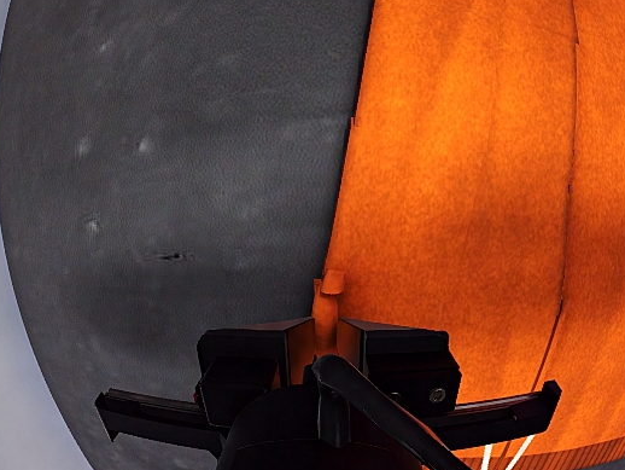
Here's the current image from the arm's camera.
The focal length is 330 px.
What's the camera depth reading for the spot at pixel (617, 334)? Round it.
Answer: Close to 0.14 m.
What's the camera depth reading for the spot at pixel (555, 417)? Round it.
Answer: Close to 0.16 m.
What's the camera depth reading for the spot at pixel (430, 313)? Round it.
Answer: Close to 0.17 m.
